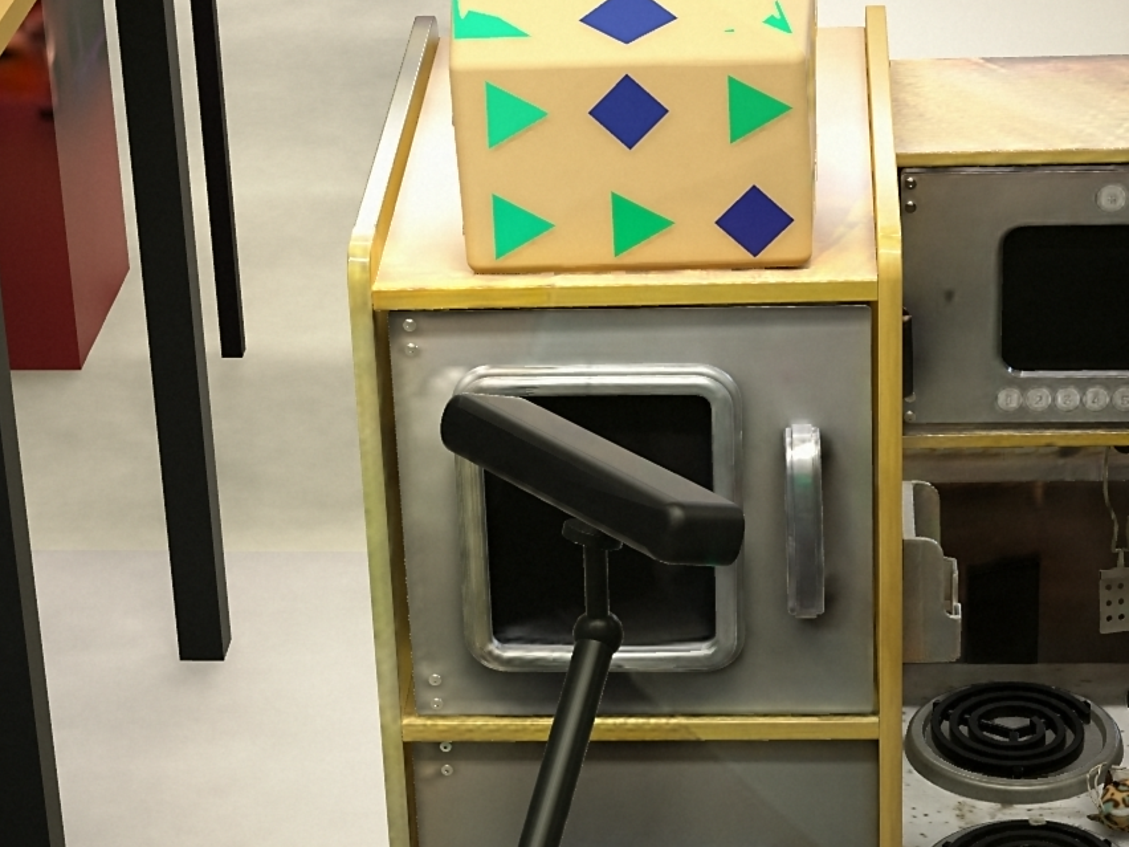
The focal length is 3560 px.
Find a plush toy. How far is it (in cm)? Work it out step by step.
Location: (1116, 798)
Opposite edges: (1107, 770), (1107, 828)
Size in pixels = 828 - 770 = 58 px
Actual size ≈ 3.5 cm
Depth = focal length · actual size / size in pixels = 3560 · 3.5 / 58 = 214.8 cm
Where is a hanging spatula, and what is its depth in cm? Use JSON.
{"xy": [1112, 594], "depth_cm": 223.0}
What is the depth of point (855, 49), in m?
2.11
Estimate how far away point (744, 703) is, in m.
1.92
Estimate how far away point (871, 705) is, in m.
1.91
